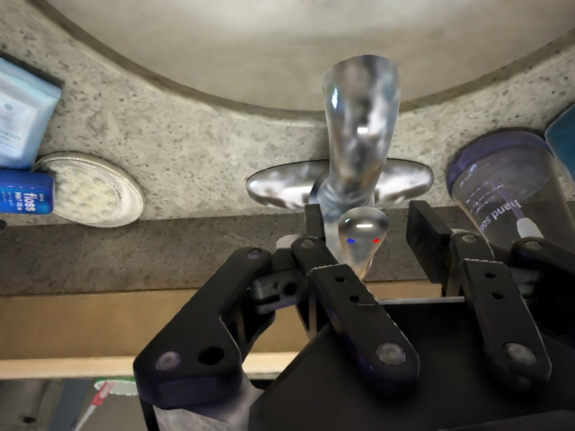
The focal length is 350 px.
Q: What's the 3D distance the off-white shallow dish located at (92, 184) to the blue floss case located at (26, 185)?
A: 47 mm.
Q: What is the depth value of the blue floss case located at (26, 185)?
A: 269 mm.
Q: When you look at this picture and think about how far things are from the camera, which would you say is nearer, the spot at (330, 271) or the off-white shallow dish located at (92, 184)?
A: The spot at (330, 271).
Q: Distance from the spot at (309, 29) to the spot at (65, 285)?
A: 329 mm.
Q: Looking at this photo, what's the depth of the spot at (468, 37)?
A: 303 mm.
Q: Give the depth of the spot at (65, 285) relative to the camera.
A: 312 mm.
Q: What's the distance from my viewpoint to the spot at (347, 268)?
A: 101 mm.
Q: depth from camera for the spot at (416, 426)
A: 64 mm.
